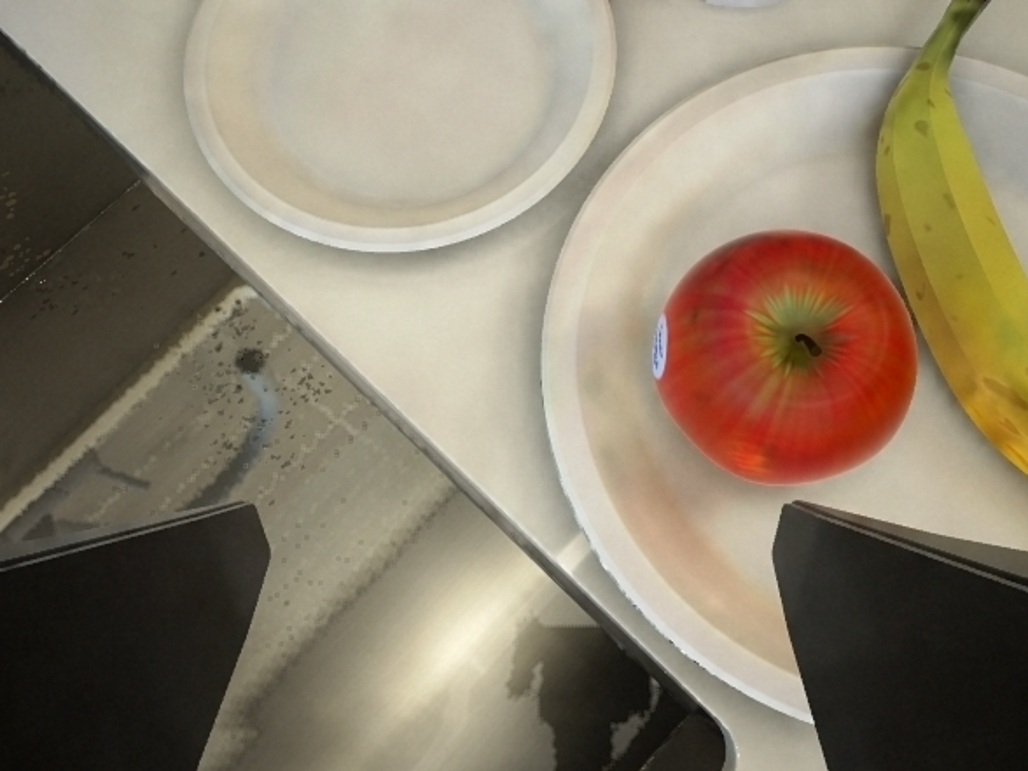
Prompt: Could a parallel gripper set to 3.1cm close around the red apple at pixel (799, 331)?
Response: No.

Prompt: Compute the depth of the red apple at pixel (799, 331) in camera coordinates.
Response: In camera coordinates, the red apple at pixel (799, 331) has a depth of 24.0cm.

